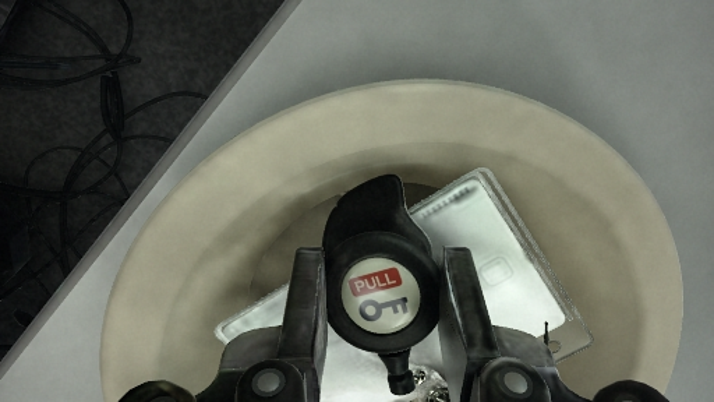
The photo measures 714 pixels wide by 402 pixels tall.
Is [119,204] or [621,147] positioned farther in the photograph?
[119,204]

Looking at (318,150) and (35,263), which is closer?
(318,150)

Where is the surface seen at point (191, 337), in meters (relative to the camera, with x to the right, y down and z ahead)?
(-0.044, 0.037, 0.144)

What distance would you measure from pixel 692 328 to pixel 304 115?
6.93 inches

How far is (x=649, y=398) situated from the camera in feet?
0.30

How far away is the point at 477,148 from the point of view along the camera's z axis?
0.411 ft

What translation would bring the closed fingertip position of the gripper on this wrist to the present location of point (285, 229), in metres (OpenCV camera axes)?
(-0.028, -0.011, 0.023)

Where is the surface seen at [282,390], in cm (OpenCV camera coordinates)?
(-1.3, 3.3, 9.4)

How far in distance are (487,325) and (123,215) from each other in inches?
4.23

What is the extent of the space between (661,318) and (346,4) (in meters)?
0.12

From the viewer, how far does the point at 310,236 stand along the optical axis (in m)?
0.17

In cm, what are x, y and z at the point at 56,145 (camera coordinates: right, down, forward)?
(-47.9, -8.8, 85.6)

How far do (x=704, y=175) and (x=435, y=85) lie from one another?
119 millimetres

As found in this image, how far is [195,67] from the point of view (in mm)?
846

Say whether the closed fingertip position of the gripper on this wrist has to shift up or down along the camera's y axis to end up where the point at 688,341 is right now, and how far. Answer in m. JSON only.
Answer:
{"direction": "down", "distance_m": 0.034}

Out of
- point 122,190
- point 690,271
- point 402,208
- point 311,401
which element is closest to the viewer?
point 311,401

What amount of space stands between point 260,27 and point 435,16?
2.446 feet

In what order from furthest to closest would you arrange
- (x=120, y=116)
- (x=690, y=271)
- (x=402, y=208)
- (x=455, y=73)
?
1. (x=120, y=116)
2. (x=690, y=271)
3. (x=455, y=73)
4. (x=402, y=208)

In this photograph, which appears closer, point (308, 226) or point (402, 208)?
point (402, 208)

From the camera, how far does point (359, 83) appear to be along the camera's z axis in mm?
153

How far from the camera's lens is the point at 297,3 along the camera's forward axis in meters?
0.14

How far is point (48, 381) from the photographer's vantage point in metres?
0.17

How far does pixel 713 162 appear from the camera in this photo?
0.18 meters

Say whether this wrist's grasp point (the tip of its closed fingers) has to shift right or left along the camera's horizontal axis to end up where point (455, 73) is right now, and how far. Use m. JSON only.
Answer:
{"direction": "right", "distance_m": 0.023}

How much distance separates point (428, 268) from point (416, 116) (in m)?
0.04

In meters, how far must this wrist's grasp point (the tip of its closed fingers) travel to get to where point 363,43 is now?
0.06

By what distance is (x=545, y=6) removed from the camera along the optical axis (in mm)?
153
